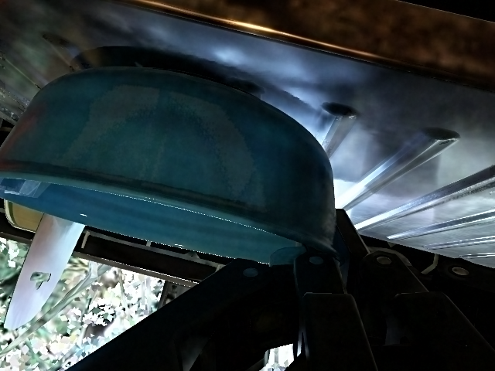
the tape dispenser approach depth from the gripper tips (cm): 6
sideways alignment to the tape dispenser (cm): 13 to the left
